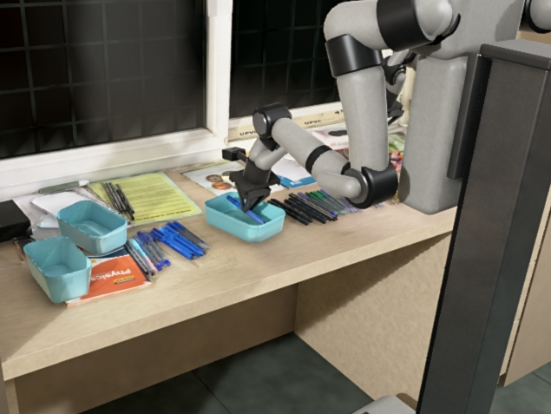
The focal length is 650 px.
Q1. distance camera the yellow printed sheet @ (160, 205)
A1. Depth: 1.59 m.

Q2. Which is further off, the spot at pixel (522, 315) or the light blue container @ (57, 256)?
A2. The spot at pixel (522, 315).

Q3. How long would a straight line from the yellow printed sheet @ (160, 205) to the light blue container @ (57, 256) be?
A3. My estimate is 0.36 m.

